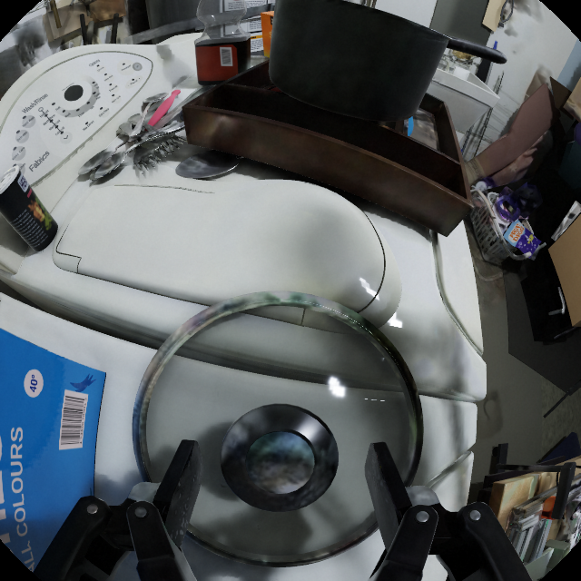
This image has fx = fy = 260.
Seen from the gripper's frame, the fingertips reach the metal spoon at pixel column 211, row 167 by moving seventy-eight millimetres to the left, one hundred sixty-eight millimetres up and one hundred seventy-four millimetres forward.
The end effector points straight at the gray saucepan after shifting ninety-nine millimetres to the right and two hundred fifty-one millimetres up.
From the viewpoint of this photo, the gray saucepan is one hundred fifty-eight millimetres away.
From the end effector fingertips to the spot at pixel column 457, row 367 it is one hundred eighty millimetres.
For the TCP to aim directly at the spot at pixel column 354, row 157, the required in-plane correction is fifty-seven millimetres to the right and one hundred sixty-two millimetres up.
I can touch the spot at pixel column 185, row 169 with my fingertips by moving one hundred five millimetres to the left, one hundred sixty-seven millimetres up and one hundred sixty-nine millimetres forward.
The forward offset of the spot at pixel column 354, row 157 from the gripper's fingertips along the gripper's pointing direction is one hundred twenty-five millimetres.
